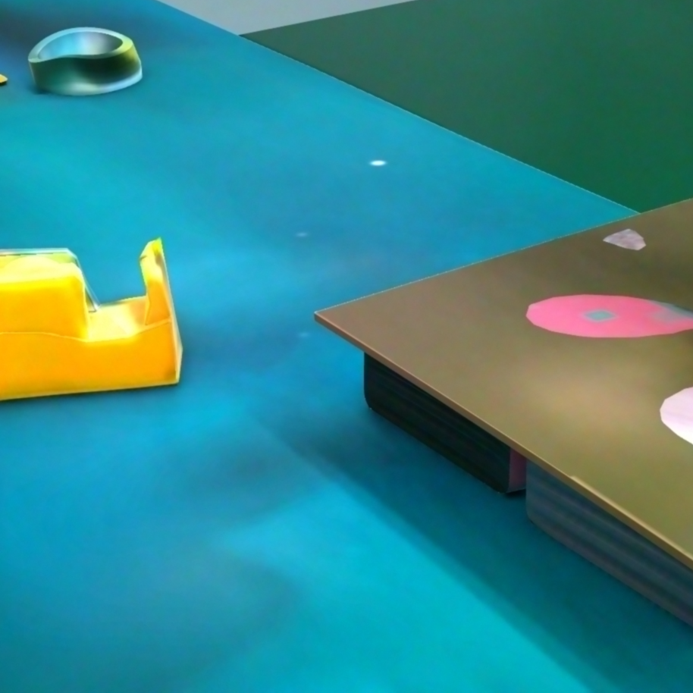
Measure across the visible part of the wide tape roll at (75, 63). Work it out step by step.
Physical span ≈ 11.3 cm
Opposite edges: (30, 68), (137, 53)
Span in the image = √((137 − 30)² + (68 − 53)²) = 108 px
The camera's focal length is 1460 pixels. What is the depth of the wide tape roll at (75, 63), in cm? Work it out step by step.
Distance from the camera = focal length × physical span / span in the image = 1460 × 11.3 / 108 = 152.8 cm
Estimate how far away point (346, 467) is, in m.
0.819
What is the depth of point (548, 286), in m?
0.849
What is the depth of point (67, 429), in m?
0.873
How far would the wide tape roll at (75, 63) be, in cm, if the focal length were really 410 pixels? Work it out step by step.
Distance from the camera = focal length × physical span / span in the image = 410 × 11.3 / 108 = 42.9 cm
